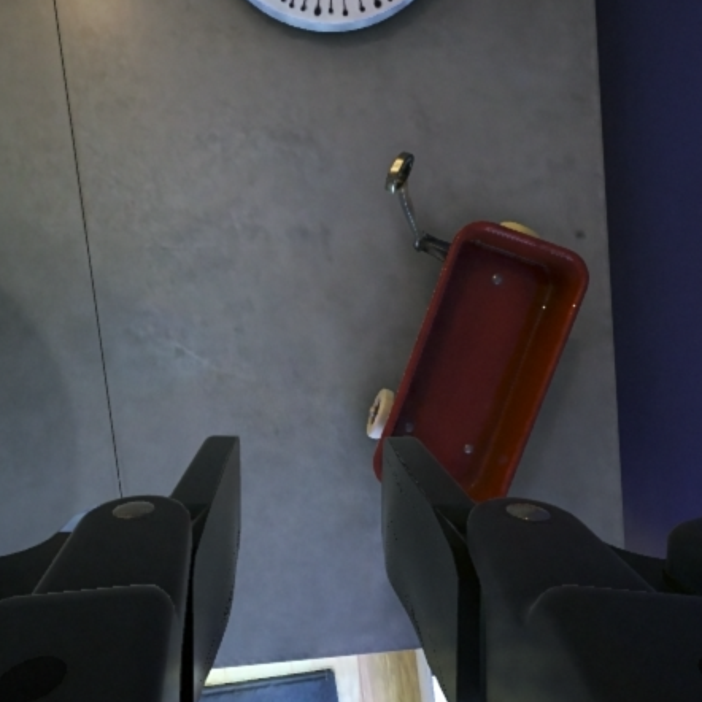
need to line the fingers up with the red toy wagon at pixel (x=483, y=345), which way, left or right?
right
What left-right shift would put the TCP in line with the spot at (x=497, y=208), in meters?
right: 0.084 m
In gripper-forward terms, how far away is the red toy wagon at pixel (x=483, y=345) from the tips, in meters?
0.096 m
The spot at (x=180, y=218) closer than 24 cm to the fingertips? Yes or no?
yes
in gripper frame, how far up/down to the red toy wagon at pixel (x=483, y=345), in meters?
up: 0.021 m
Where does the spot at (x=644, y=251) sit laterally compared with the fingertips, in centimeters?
right: 15.9 cm
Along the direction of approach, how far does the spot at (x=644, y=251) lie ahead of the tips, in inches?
5.5 in
